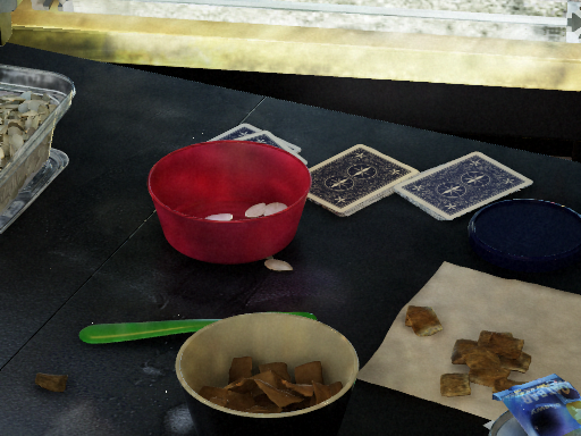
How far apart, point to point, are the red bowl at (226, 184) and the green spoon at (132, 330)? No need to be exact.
0.2 m.
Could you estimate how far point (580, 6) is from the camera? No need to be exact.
1.9 m.
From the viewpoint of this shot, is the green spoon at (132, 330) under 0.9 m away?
No.
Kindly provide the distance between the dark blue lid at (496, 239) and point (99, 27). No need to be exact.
0.5 m.
